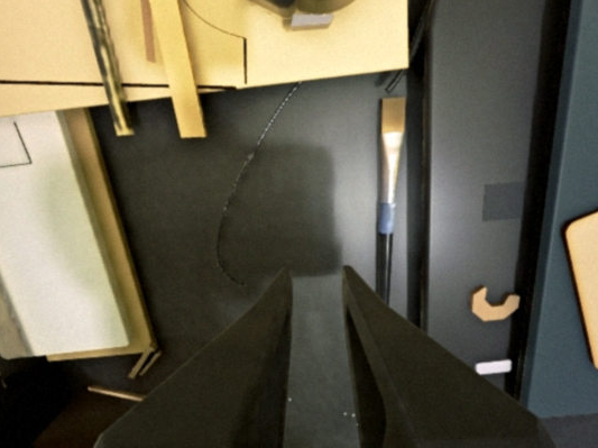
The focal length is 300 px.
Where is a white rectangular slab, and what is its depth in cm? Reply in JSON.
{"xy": [54, 263], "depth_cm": 15.4}
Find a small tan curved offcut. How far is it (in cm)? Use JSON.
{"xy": [500, 309], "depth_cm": 15.4}
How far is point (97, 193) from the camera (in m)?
0.150
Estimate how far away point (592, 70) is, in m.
0.112
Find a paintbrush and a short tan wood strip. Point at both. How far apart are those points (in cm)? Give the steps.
Paintbrush: pixel (397, 115), depth: about 14.2 cm
Short tan wood strip: pixel (185, 94), depth: about 12.6 cm
Gap across the image: about 9.5 cm
Depth gap = 14.2 - 12.6 = 1.6 cm
Straight-line distance = sqrt(gap across the image^2 + depth gap^2) = sqrt(9.5^2 + 1.6^2) = 9.6 cm
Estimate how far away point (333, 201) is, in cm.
15.9
